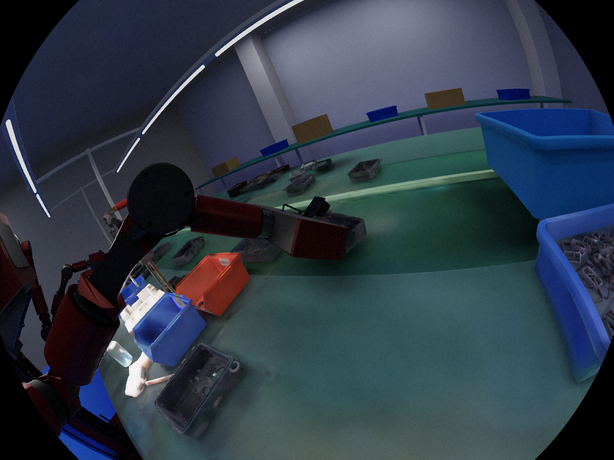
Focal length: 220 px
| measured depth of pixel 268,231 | 29 centimetres |
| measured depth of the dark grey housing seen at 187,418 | 20 centimetres |
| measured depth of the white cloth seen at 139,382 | 26 centimetres |
